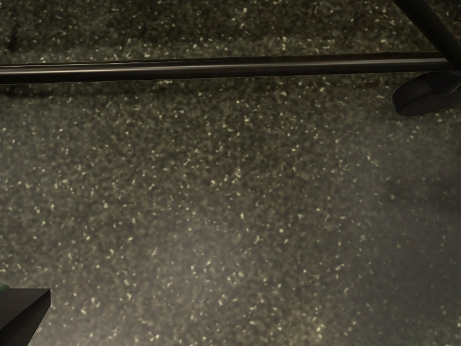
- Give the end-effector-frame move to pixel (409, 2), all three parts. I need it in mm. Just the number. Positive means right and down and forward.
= +153, -160, +381
